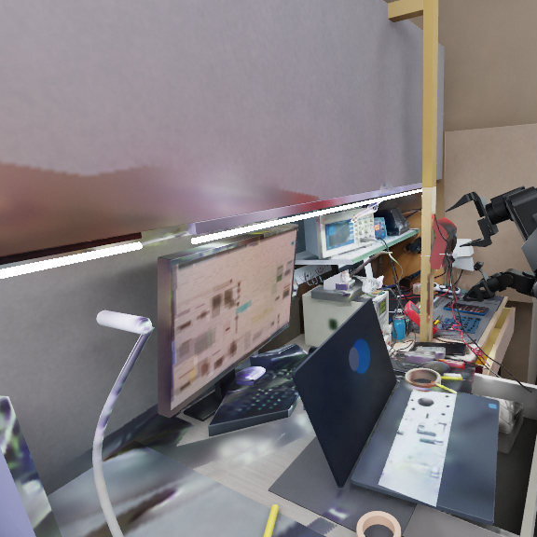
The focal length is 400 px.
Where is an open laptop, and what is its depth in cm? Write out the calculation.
Pixel: (446, 431)
Endpoints: (376, 427), (496, 463)
Apparent span = sqrt((496 - 376)^2 + (463 - 427)^2) = 125 px
Real span: about 25.0 cm
Depth = focal length * real span / apparent span = 400 * 25.0 / 125 = 80.0 cm
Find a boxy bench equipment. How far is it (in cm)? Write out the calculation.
Pixel: (322, 293)
Endpoints: (319, 299), (383, 278)
Apparent span = sqrt((383 - 319)^2 + (299 - 278)^2) = 67 px
Real span: about 23.5 cm
Depth = focal length * real span / apparent span = 400 * 23.5 / 67 = 140.3 cm
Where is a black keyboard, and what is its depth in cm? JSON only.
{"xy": [280, 387], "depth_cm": 109.7}
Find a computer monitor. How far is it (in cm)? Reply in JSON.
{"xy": [202, 293], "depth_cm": 83.3}
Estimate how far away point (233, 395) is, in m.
1.056
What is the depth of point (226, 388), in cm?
107.3
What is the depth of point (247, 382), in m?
1.100
